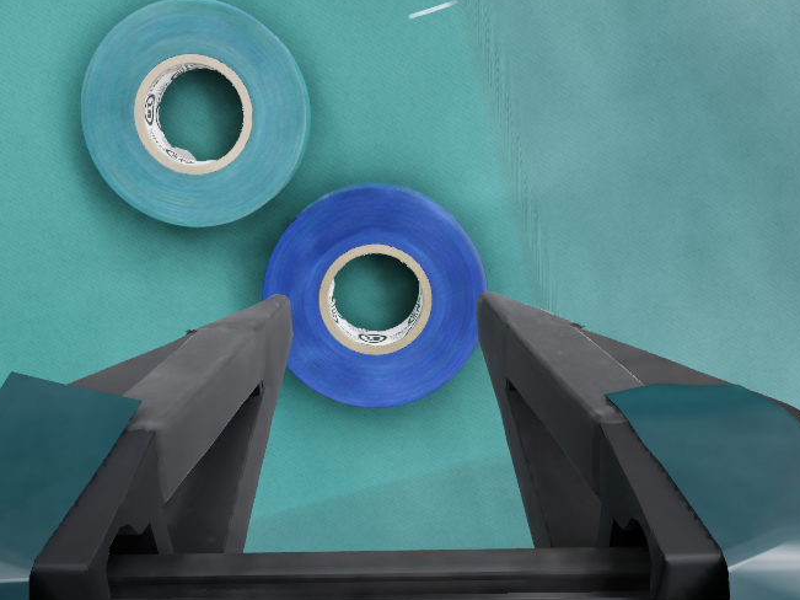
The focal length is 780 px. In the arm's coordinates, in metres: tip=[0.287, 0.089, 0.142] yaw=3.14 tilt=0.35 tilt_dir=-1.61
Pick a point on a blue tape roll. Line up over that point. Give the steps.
Blue tape roll: at (430, 228)
Spot straight below the gripper: (379, 252)
Gap right in the image ≈ 0.017 m
Gap up in the image ≈ 0.008 m
Image right, in the arm's axes = (cos(yaw), sin(yaw)) = (cos(3.14), sin(3.14)) = (-1.000, 0.002)
Image up, in the arm's axes = (-sin(yaw), cos(yaw)) = (-0.002, -1.000)
Move = gap right · image right + gap up · image up = 0.017 · (-1.000, 0.002) + 0.008 · (-0.002, -1.000) = (-0.017, -0.008) m
New position = tip + move = (0.287, 0.089) + (-0.017, -0.008) = (0.270, 0.081) m
Length of the move = √((-0.017)² + (-0.008)²) = 0.019 m
Already lined up (within 0.02 m)? 0.019 < 0.02, so yes
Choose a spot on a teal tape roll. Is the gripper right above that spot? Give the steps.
Teal tape roll: at (111, 82)
Spot straight below the gripper: (379, 252)
Gap right in the image ≈ -0.084 m
Gap up in the image ≈ 0.057 m
Image right, in the arm's axes = (cos(yaw), sin(yaw)) = (cos(3.14), sin(3.14)) = (-1.000, 0.002)
Image up, in the arm's axes = (-sin(yaw), cos(yaw)) = (-0.002, -1.000)
Move = gap right · image right + gap up · image up = -0.084 · (-1.000, 0.002) + 0.057 · (-0.002, -1.000) = (0.084, -0.057) m
New position = tip + move = (0.287, 0.089) + (0.084, -0.057) = (0.371, 0.032) m
Length of the move = √(0.084² + (-0.057)²) = 0.102 m
Lined up (within 0.02 m)? 0.102 ≥ 0.02, so no
